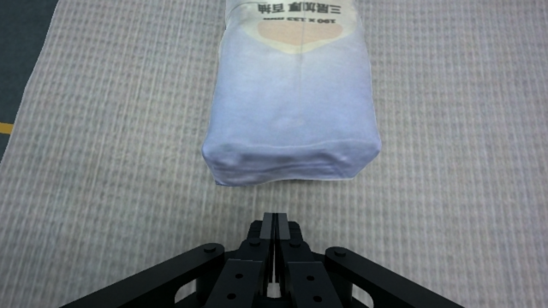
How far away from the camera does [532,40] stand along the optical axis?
272mm

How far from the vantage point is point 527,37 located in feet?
0.895

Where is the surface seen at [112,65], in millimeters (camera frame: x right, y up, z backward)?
(-174, 96, -264)

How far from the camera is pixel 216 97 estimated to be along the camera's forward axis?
0.150 metres

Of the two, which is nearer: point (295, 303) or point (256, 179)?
point (295, 303)

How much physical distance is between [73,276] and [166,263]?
7.70 inches

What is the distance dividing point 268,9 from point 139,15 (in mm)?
200

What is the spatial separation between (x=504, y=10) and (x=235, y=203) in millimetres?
372

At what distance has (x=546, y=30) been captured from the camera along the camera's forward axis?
0.275 meters

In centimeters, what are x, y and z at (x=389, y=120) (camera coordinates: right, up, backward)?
(11.7, 3.4, -24.9)

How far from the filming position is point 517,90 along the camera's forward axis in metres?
0.257

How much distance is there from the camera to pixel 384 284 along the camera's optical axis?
0.081 m

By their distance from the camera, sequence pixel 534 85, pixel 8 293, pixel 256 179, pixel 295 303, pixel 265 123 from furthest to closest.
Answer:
pixel 534 85 → pixel 8 293 → pixel 256 179 → pixel 265 123 → pixel 295 303

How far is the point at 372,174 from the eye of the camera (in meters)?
0.236

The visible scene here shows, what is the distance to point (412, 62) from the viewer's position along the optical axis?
265 millimetres

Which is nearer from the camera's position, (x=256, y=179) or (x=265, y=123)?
(x=265, y=123)

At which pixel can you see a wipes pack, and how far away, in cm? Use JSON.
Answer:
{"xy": [288, 123], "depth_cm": 14.4}

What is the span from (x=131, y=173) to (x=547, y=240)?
0.389 meters
